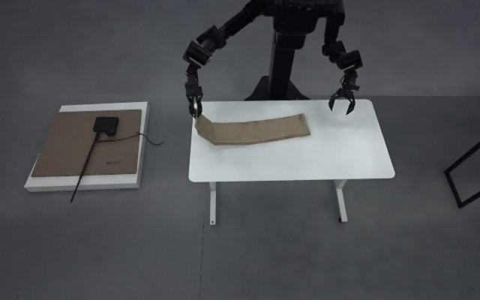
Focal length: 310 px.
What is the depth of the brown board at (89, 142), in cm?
264.6
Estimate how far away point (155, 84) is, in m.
3.220
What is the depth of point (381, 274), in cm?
226.5
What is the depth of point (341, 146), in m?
1.903
